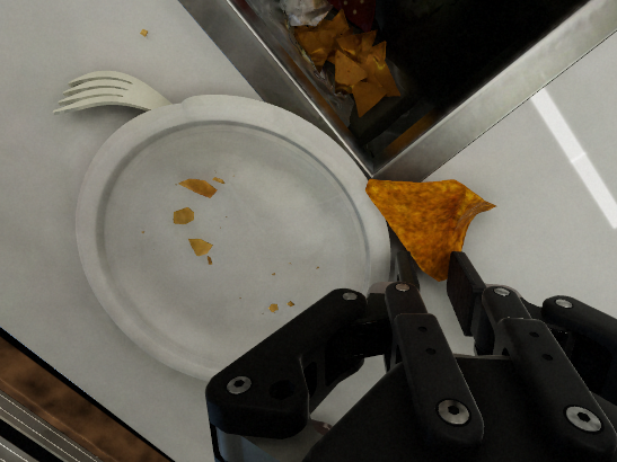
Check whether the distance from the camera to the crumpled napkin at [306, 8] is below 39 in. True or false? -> true
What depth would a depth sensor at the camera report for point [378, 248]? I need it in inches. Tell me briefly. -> Around 6.4 in.
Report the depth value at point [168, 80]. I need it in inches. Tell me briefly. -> 6.6 in from the camera.
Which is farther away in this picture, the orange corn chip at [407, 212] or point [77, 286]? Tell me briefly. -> Probably point [77, 286].
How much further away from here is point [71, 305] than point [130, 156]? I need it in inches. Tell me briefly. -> I'd say 1.9 in.
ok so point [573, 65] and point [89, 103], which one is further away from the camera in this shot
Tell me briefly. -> The farther one is point [89, 103].
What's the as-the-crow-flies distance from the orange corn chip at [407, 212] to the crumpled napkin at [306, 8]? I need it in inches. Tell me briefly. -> Roughly 13.9 in in a straight line.
